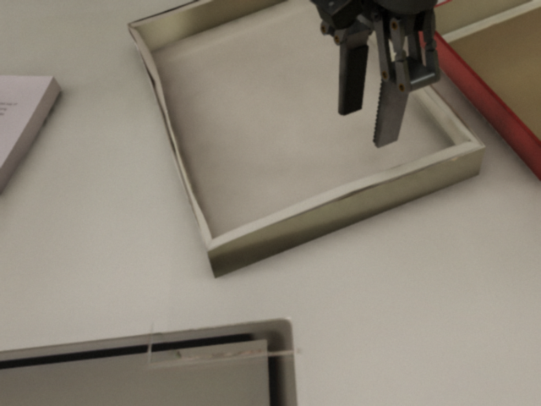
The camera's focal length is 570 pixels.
Prompt: Guess how far the grey cable port cover at pixel (259, 329) is from the lens. Use mm. Answer in a sentence.
Response: I'd estimate 495 mm.

Prompt: How far is point (316, 19) from where the picture was taken, in mm? Tell me briefly.
Response: 725 mm.

Prompt: distance camera point (377, 386)
Use mm. Tell me briefly.
Response: Looks like 450 mm.

Prompt: Please verify whether the lens is less than 400 mm from point (225, 79).
Response: No

Prompt: Which would the camera see as farther away: point (125, 21) or point (458, 402)? Answer in a sentence.
Response: It's point (125, 21).

Prompt: Depth to point (353, 251), please. Use mm. Tell me briefly.
Response: Roughly 525 mm.

Prompt: please estimate depth for point (383, 334)
Use mm. Answer in a sentence.
Response: It's roughly 474 mm from the lens.

